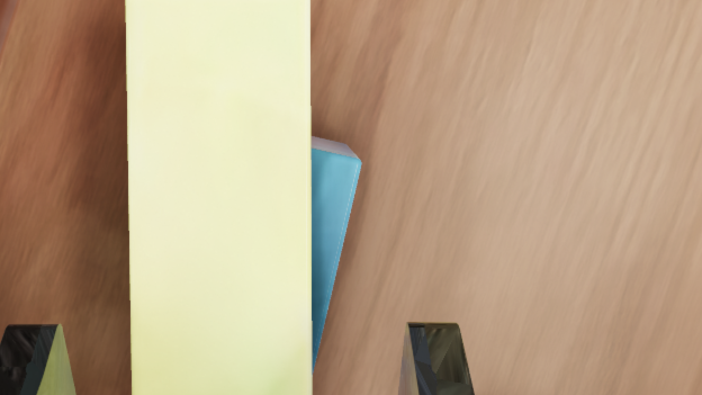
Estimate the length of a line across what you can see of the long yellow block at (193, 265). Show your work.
Physical size ≈ 2.9 cm
Opposite edges: (129, 266), (311, 264)
Apparent size = sqrt((311 - 129)^2 + (266 - 264)^2) = 182 px
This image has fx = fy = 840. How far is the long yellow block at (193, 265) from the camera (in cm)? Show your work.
Distance = focal length * physical size / apparent size = 840 * 2.9 / 182 = 13.4 cm
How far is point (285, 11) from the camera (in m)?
0.134
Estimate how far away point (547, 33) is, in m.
0.179
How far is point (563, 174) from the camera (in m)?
0.181
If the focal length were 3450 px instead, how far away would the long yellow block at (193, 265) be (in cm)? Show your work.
Distance = focal length * physical size / apparent size = 3450 * 2.9 / 182 = 55.0 cm
